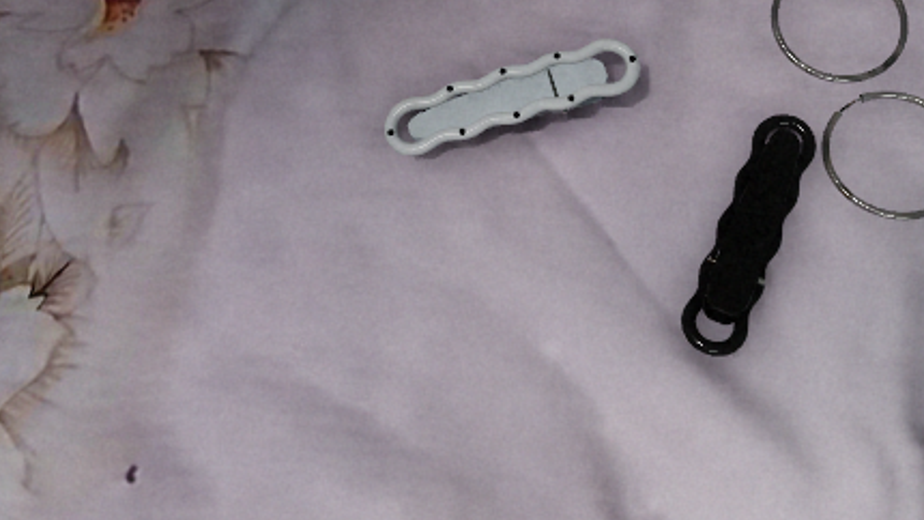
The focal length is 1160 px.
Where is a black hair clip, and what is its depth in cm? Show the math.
Position in the image: (742, 291)
Opposite edges: (718, 223), (780, 246)
Apparent span = √((780 - 718)² + (246 - 223)²) = 66 px
Physical span ≈ 1.5 cm
Depth = focal length · physical span / apparent span = 1160 · 1.5 / 66 = 26.4 cm
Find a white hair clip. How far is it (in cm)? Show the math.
Position in the image: (544, 76)
Opposite edges: (384, 133), (638, 59)
Apparent span = √((638 - 384)² + (133 - 59)²) = 265 px
Physical span ≈ 6.3 cm
Depth = focal length · physical span / apparent span = 1160 · 6.3 / 265 = 27.6 cm
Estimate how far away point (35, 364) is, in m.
0.268
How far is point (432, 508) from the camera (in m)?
0.247
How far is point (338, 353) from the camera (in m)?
0.268
